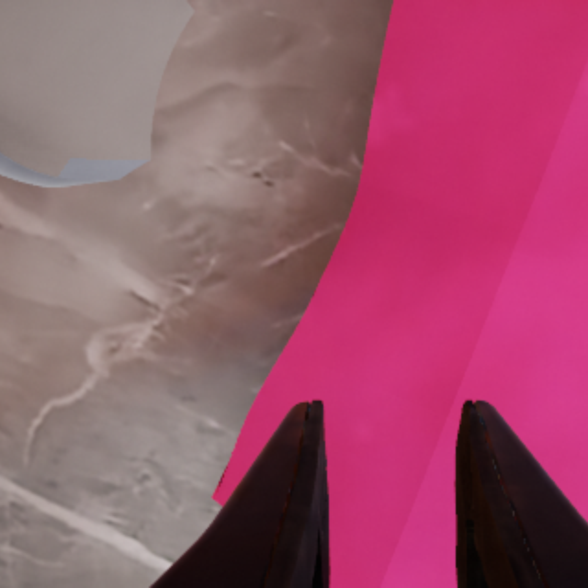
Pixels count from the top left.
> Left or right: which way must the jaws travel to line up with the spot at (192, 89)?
left
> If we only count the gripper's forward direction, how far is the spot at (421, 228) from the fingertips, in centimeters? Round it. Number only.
9
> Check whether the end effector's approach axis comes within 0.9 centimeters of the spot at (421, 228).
Nope
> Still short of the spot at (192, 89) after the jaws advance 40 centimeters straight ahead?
Nope
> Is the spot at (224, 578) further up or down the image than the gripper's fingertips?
Down
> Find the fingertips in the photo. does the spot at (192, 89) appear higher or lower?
Higher
